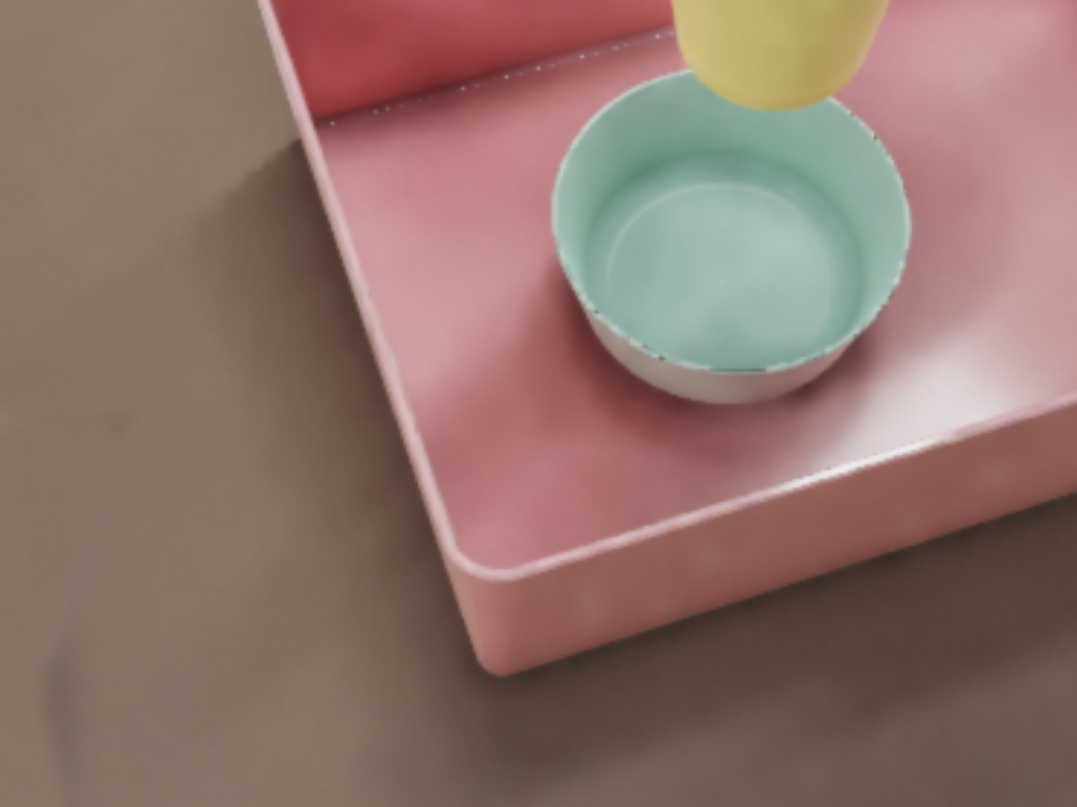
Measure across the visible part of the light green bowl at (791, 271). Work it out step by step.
Actual size: about 11.8 cm
Edges: (552, 207), (899, 276)
Apparent size = sqrt((899 - 552)^2 + (276 - 207)^2) = 354 px
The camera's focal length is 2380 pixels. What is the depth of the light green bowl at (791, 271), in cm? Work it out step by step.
Depth = focal length * actual size / apparent size = 2380 * 11.8 / 354 = 79.3 cm
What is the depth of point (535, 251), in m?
0.84
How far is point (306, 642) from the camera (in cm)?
76.1
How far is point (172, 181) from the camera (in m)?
0.85
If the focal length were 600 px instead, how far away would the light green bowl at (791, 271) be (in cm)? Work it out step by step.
Depth = focal length * actual size / apparent size = 600 * 11.8 / 354 = 20.0 cm
